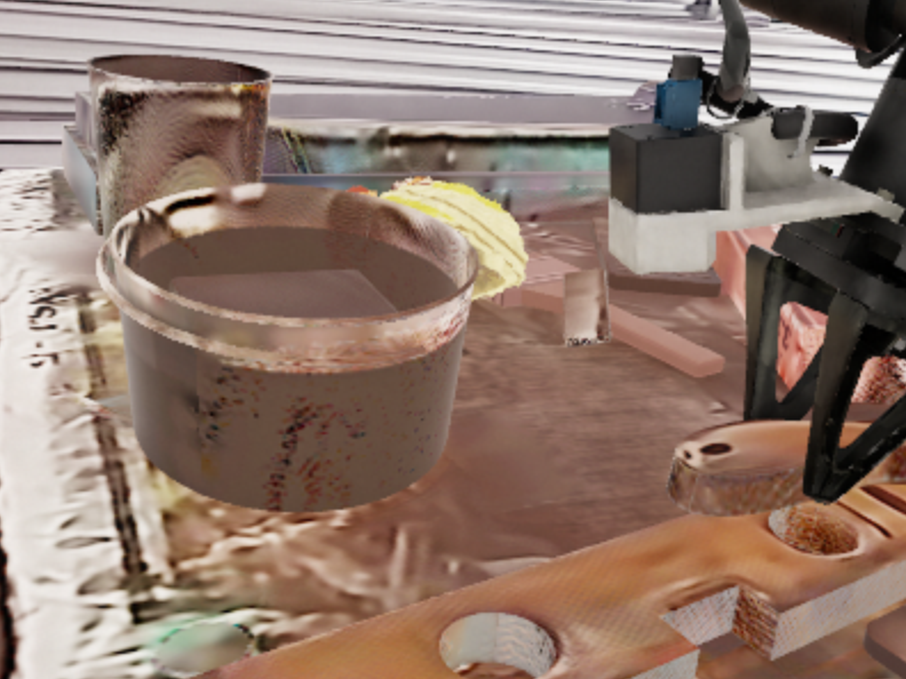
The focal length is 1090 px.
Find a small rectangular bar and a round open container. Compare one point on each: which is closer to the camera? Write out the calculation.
Small rectangular bar: pixel (589, 325), depth ≈ 60.2 cm
Round open container: pixel (326, 337), depth ≈ 38.1 cm
Depths: 38.1 < 60.2
Closer: round open container
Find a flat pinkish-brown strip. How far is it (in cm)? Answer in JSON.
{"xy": [650, 339], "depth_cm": 59.9}
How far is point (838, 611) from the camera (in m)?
0.37
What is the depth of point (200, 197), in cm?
52.8
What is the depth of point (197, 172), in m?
0.61
